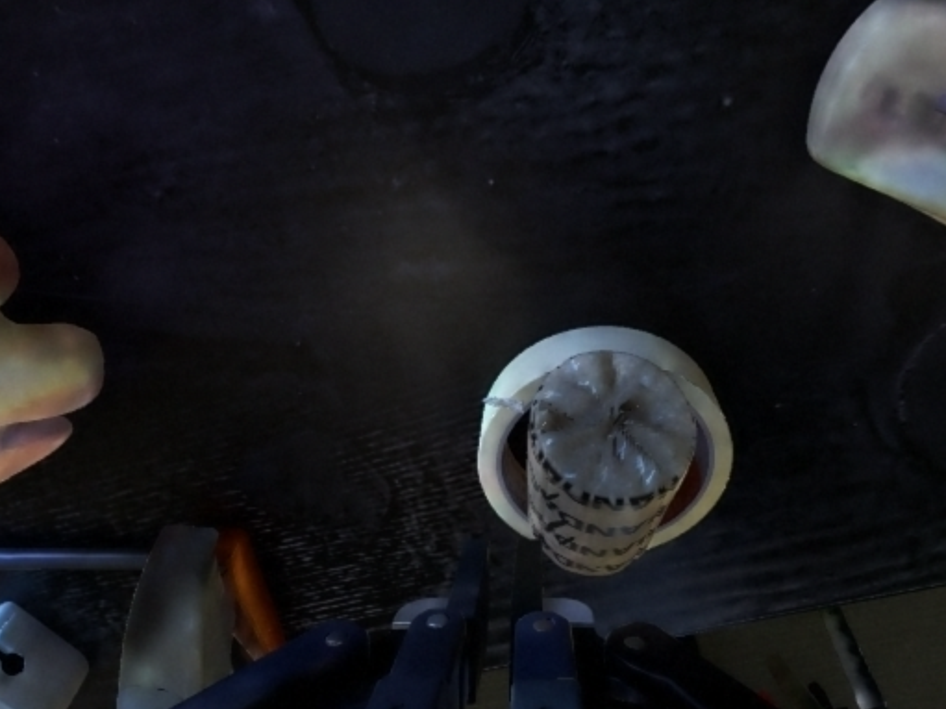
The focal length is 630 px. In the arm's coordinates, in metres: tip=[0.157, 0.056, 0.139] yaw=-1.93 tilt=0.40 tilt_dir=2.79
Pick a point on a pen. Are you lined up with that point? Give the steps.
Pen: pixel (50, 556)
Going straight down, the gripper lands at: (515, 398)
Gap right in the picture: about -0.204 m
Gap up in the picture: about -0.079 m
Picture right, in the arm's axes = (cos(yaw), sin(yaw)) = (cos(-1.93), sin(-1.93)) = (-0.352, -0.936)
Picture up, in the arm's axes = (-sin(yaw), cos(yaw)) = (0.936, -0.352)
Move = gap right * picture right + gap up * picture up = -0.204 * (-0.352, -0.936) + (-0.079) * (0.936, -0.352) = (-0.002, 0.219) m
Target = tip + move = (0.157, 0.056) + (-0.002, 0.219) = (0.155, 0.275) m
Length of the move = sqrt((-0.002)^2 + 0.219^2) = 0.219 m
Lined up (within 0.02 m)? 0.219 >= 0.02, so no
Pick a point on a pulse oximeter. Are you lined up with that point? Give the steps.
Pulse oximeter: pixel (4, 646)
Going straight down, the gripper lands at: (515, 398)
Gap right in the picture: about -0.231 m
Gap up in the picture: about -0.122 m
Picture right, in the arm's axes = (cos(yaw), sin(yaw)) = (cos(-1.93), sin(-1.93)) = (-0.352, -0.936)
Picture up, in the arm's axes = (-sin(yaw), cos(yaw)) = (0.936, -0.352)
Move = gap right * picture right + gap up * picture up = -0.231 * (-0.352, -0.936) + (-0.122) * (0.936, -0.352) = (-0.033, 0.259) m
Target = tip + move = (0.157, 0.056) + (-0.033, 0.259) = (0.124, 0.315) m
Length of the move = sqrt((-0.033)^2 + 0.259^2) = 0.261 m
Lined up (within 0.02 m)? 0.261 >= 0.02, so no
